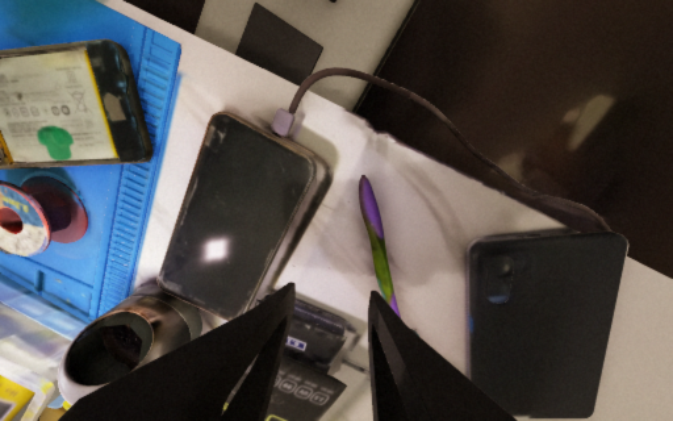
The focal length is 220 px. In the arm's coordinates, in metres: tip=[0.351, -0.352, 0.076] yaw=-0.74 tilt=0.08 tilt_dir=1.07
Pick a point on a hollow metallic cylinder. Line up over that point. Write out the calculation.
Hollow metallic cylinder: pixel (90, 371)
Spot straight below the gripper: (339, 243)
Gap right in the picture ≈ -0.180 m
Gap up in the picture ≈ -0.105 m
Picture right, in the arm's axes = (cos(yaw), sin(yaw)) = (cos(-0.74), sin(-0.74)) = (0.738, -0.674)
Picture up, in the arm's axes = (-sin(yaw), cos(yaw)) = (0.674, 0.738)
Move = gap right × picture right + gap up × picture up = -0.180 × (0.738, -0.674) + (-0.105) × (0.674, 0.738) = (-0.204, 0.044) m
Target = tip + move = (0.351, -0.352) + (-0.204, 0.044) = (0.147, -0.308) m
Distance to move = √((-0.204)² + 0.044²) = 0.209 m
Lined up before moving (within 0.02 m)? 0.209 ≥ 0.02, so no
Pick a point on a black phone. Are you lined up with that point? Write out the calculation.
Black phone: pixel (235, 242)
Spot straight below the gripper: (339, 243)
Gap right in the picture ≈ -0.077 m
Gap up in the picture ≈ -0.001 m
Picture right, in the arm's axes = (cos(yaw), sin(yaw)) = (cos(-0.74), sin(-0.74)) = (0.738, -0.674)
Picture up, in the arm's axes = (-sin(yaw), cos(yaw)) = (0.674, 0.738)
Move = gap right × picture right + gap up × picture up = -0.077 × (0.738, -0.674) + (-0.001) × (0.674, 0.738) = (-0.058, 0.051) m
Target = tip + move = (0.351, -0.352) + (-0.058, 0.051) = (0.293, -0.301) m
Distance to move = √((-0.058)² + 0.051²) = 0.077 m
Lined up (within 0.02 m)? 0.077 ≥ 0.02, so no
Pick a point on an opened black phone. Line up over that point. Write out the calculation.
Opened black phone: pixel (67, 132)
Spot straight below the gripper: (339, 243)
Gap right in the picture ≈ -0.193 m
Gap up in the picture ≈ 0.068 m
Picture right, in the arm's axes = (cos(yaw), sin(yaw)) = (cos(-0.74), sin(-0.74)) = (0.738, -0.674)
Picture up, in the arm's axes = (-sin(yaw), cos(yaw)) = (0.674, 0.738)
Move = gap right × picture right + gap up × picture up = -0.193 × (0.738, -0.674) + 0.068 × (0.674, 0.738) = (-0.097, 0.180) m
Target = tip + move = (0.351, -0.352) + (-0.097, 0.180) = (0.254, -0.172) m
Distance to move = √((-0.097)² + 0.180²) = 0.204 m
Lined up before moving (within 0.02 m)? 0.204 ≥ 0.02, so no
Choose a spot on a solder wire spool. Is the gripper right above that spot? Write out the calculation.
Solder wire spool: pixel (45, 208)
Spot straight below the gripper: (339, 243)
Gap right in the picture ≈ -0.218 m
Gap up in the picture ≈ 0.012 m
Picture right, in the arm's axes = (cos(yaw), sin(yaw)) = (cos(-0.74), sin(-0.74)) = (0.738, -0.674)
Picture up, in the arm's axes = (-sin(yaw), cos(yaw)) = (0.674, 0.738)
Move = gap right × picture right + gap up × picture up = -0.218 × (0.738, -0.674) + 0.012 × (0.674, 0.738) = (-0.153, 0.156) m
Target = tip + move = (0.351, -0.352) + (-0.153, 0.156) = (0.198, -0.196) m
Distance to move = √((-0.153)² + 0.156²) = 0.219 m
Lined up (within 0.02 m)? 0.219 ≥ 0.02, so no
